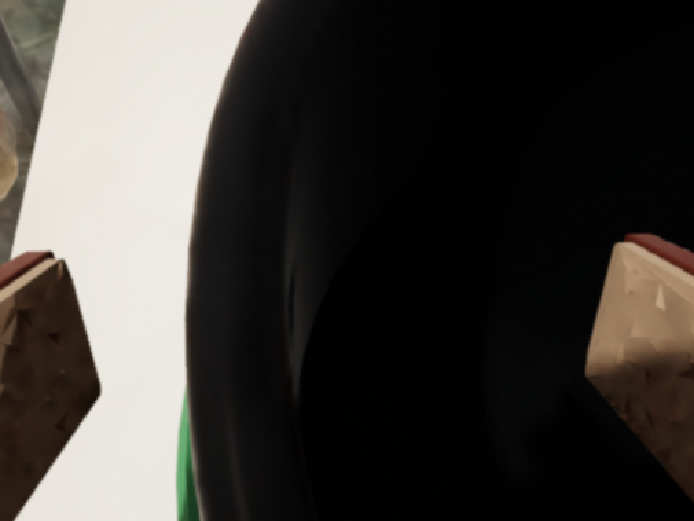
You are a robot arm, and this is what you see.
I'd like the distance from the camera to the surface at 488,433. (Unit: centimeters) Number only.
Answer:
27.2
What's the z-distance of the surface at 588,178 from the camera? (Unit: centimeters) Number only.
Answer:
21.7
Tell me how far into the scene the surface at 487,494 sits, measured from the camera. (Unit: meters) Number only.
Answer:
0.256
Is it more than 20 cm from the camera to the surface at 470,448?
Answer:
Yes.
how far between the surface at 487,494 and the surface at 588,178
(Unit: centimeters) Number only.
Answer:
16.9
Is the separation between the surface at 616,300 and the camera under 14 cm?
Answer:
Yes.
